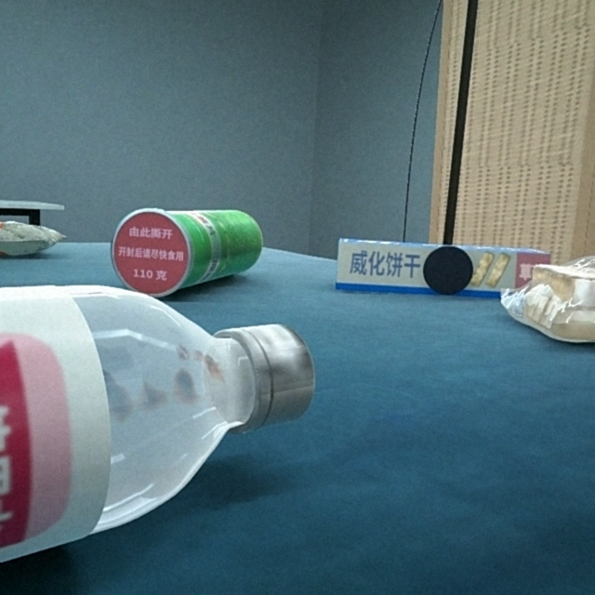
> is the camera less than 42 cm away from the surface at <363, 530>
yes
> Distance of the blue cookie box near <518, 264> from the lens, in centimetres? Roughly is fine.
63 cm
> Does the camera see the surface at <145, 234> at a greater distance than the surface at <218, 486>?
yes
> How do the surface at <476, 275> and the surface at <456, 60> compare, which is closer to the camera?
the surface at <476, 275>
> Where along the depth axis is the surface at <100, 589>, counting from the camera, in centimetres? Roughly is fine.
14 cm
